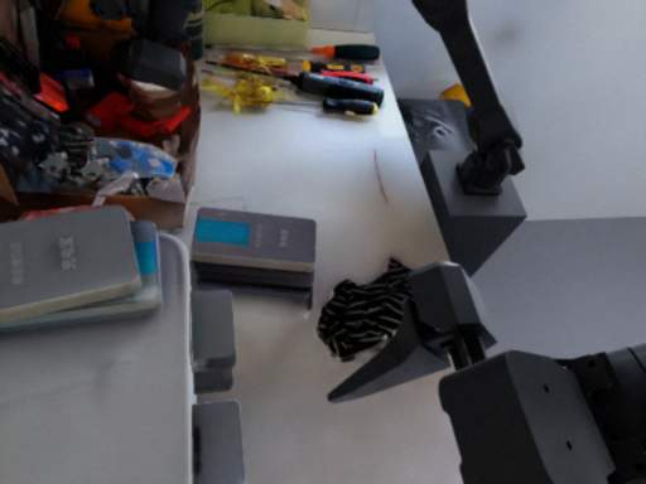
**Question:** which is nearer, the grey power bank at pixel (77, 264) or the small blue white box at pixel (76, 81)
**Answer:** the grey power bank

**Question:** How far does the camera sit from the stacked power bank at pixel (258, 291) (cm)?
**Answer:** 60 cm

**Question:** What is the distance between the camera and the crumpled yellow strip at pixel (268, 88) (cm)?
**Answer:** 79 cm

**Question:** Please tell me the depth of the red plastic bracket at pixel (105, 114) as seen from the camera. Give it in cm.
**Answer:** 69 cm

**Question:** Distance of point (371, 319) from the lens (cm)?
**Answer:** 60 cm

